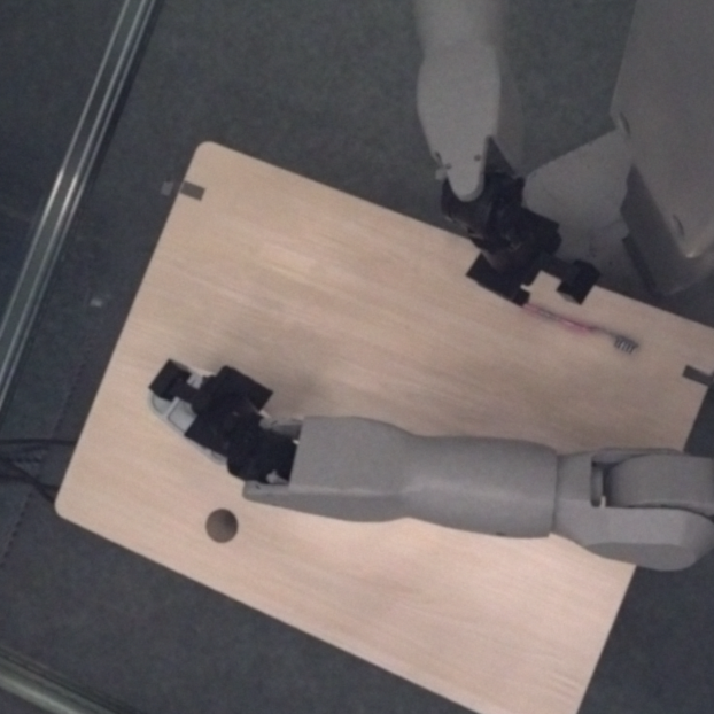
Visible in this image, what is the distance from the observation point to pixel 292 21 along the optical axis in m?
1.914

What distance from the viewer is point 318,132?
187.7 centimetres

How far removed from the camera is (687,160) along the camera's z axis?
0.701m

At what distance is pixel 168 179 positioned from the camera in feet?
4.206

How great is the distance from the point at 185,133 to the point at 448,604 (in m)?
1.303

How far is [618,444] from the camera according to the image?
107.9 cm

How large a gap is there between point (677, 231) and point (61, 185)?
4.953 feet

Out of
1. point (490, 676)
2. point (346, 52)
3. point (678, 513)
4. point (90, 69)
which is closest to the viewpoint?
point (678, 513)

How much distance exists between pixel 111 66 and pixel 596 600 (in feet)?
5.173

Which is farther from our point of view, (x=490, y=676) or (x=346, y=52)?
(x=346, y=52)

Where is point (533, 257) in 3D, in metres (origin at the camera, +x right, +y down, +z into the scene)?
(0.199, -0.111, 0.917)

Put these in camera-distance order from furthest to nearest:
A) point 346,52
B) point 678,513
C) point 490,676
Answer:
point 346,52 > point 490,676 > point 678,513

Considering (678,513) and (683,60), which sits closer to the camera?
(683,60)

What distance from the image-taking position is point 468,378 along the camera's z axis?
1128mm

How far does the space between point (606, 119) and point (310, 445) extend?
3.949 ft

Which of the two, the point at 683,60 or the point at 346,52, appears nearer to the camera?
the point at 683,60

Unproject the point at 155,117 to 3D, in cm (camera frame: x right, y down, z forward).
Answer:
(-46.8, -55.9, 196.3)

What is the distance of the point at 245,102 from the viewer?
1.920 metres

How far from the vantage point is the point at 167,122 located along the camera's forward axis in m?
1.956

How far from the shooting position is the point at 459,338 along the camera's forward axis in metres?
1.136

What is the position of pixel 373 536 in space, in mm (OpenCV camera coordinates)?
(24, 248, 1136)

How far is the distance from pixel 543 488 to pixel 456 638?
37.7cm

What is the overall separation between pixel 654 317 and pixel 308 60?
1.144 meters
